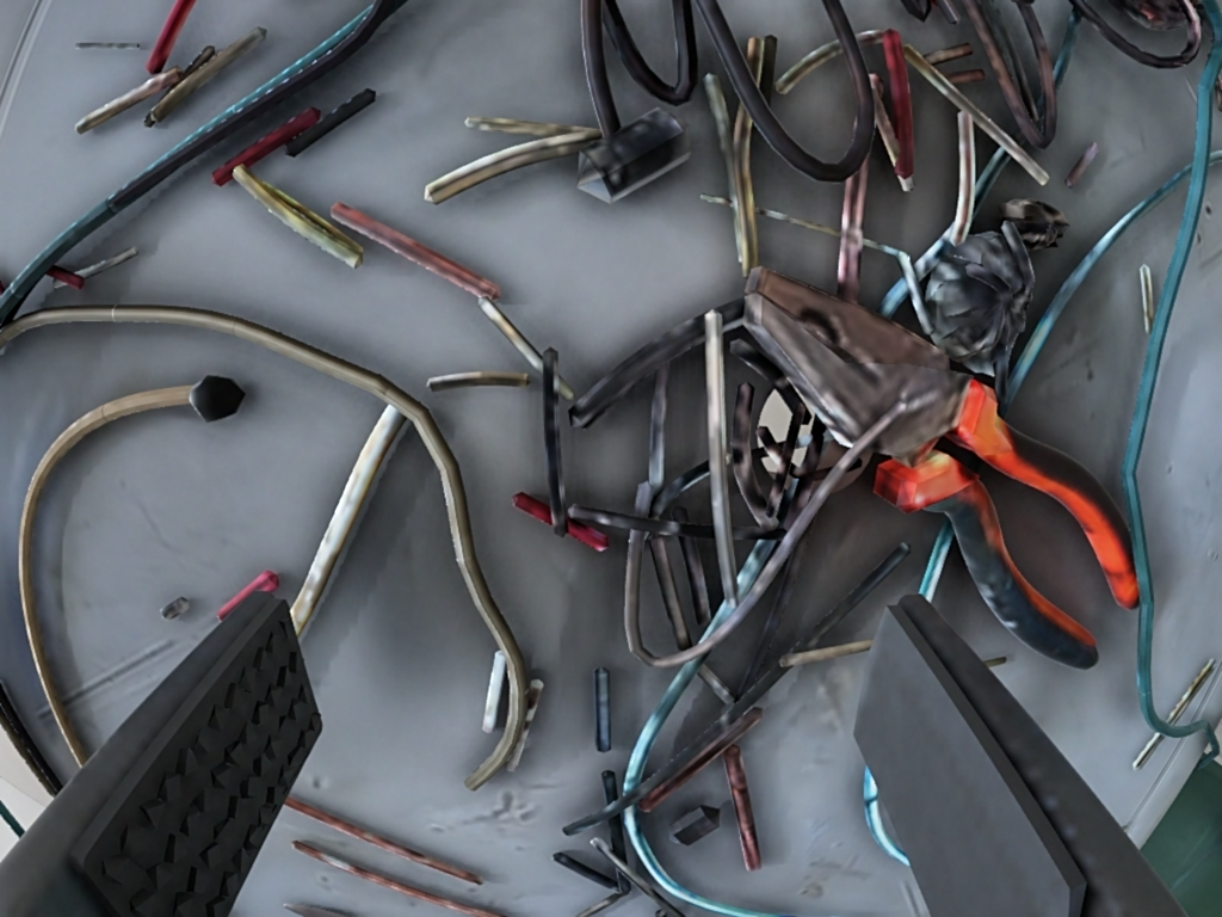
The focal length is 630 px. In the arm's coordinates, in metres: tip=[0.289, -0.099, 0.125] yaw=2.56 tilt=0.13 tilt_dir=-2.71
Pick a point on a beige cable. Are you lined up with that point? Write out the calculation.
Beige cable: pixel (217, 398)
Where the gripper would land: (573, 512)
Offset right in the picture ≈ -0.093 m
Offset up in the picture ≈ 0.034 m
Picture right, in the arm's axes = (cos(yaw), sin(yaw)) = (cos(2.56), sin(2.56)) = (-0.836, 0.549)
Picture up, in the arm's axes = (-sin(yaw), cos(yaw)) = (-0.549, -0.836)
Move = offset right × picture right + offset up × picture up = -0.093 × (-0.836, 0.549) + 0.034 × (-0.549, -0.836) = (0.059, -0.079) m
New position = tip + move = (0.289, -0.099) + (0.059, -0.079) = (0.348, -0.178) m
Distance to move = √(0.059² + (-0.079)²) = 0.099 m
Lined up (within 0.02 m)? 0.099 ≥ 0.02, so no
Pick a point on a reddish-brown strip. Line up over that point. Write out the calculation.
Reddish-brown strip: pixel (746, 817)
Where the gripper would land: (573, 512)
Offset right in the picture ≈ 0.056 m
Offset up in the picture ≈ -0.110 m
Picture right, in the arm's axes = (cos(yaw), sin(yaw)) = (cos(2.56), sin(2.56)) = (-0.836, 0.549)
Picture up, in the arm's axes = (-sin(yaw), cos(yaw)) = (-0.549, -0.836)
Move = offset right × picture right + offset up × picture up = 0.056 × (-0.836, 0.549) + (-0.110) × (-0.549, -0.836) = (0.014, 0.123) m
New position = tip + move = (0.289, -0.099) + (0.014, 0.123) = (0.303, 0.024) m
Distance to move = √(0.014² + 0.123²) = 0.124 m
Lined up before moving (within 0.02 m)? 0.124 ≥ 0.02, so no
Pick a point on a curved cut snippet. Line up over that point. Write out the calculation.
Curved cut snippet: pixel (801, 72)
Where the gripper would land: (573, 512)
Offset right in the picture ≈ 0.060 m
Offset up in the picture ≈ 0.120 m
Picture right, in the arm's axes = (cos(yaw), sin(yaw)) = (cos(2.56), sin(2.56)) = (-0.836, 0.549)
Picture up, in the arm's axes = (-sin(yaw), cos(yaw)) = (-0.549, -0.836)
Move = offset right × picture right + offset up × picture up = 0.060 × (-0.836, 0.549) + 0.120 × (-0.549, -0.836) = (-0.116, -0.067) m
New position = tip + move = (0.289, -0.099) + (-0.116, -0.067) = (0.173, -0.166) m
Distance to move = √((-0.116)² + (-0.067)²) = 0.134 m
Lined up before moving (within 0.02 m)? 0.134 ≥ 0.02, so no
